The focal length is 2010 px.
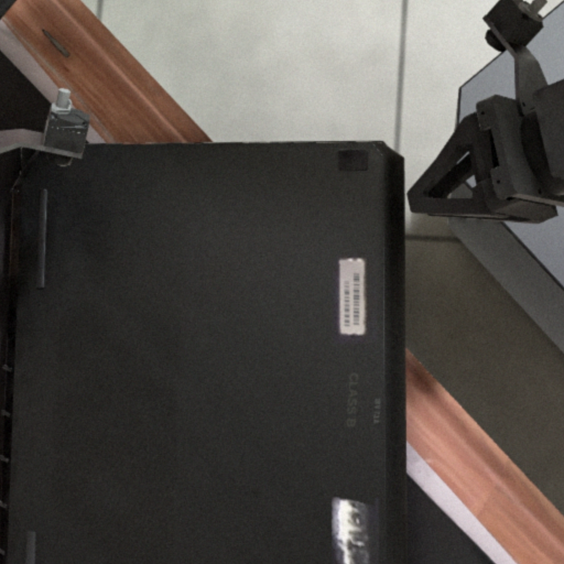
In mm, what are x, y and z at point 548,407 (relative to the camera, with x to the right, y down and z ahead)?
(285, 134, 2160)

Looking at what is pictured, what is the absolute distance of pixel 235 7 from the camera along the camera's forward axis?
89.94 inches

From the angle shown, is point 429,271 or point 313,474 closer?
point 313,474

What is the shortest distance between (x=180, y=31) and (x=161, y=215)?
0.964 m

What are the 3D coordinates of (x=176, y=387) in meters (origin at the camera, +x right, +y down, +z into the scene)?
(-0.069, 0.069, 1.320)

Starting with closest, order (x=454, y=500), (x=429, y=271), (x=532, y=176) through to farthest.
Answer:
(x=532, y=176)
(x=454, y=500)
(x=429, y=271)

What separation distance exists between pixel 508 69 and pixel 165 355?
0.776m

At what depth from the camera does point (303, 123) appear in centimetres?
224.8

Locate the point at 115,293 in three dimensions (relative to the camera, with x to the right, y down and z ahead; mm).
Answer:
(-111, 8, 1337)

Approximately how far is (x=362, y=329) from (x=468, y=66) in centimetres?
98.3

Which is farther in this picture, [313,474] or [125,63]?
[125,63]

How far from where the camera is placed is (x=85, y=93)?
140.1 cm

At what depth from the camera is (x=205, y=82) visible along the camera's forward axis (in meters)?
2.265

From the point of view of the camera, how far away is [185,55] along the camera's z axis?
2274 mm

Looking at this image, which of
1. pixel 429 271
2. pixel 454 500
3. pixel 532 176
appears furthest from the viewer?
pixel 429 271

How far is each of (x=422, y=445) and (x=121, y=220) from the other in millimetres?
250

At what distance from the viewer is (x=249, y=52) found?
2271 millimetres

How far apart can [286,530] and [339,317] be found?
14.4cm

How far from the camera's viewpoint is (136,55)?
227.7cm

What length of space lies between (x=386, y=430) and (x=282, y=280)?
12.1cm

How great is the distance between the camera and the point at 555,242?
1.950 m

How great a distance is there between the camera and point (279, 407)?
4.310ft

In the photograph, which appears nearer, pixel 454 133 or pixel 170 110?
pixel 454 133
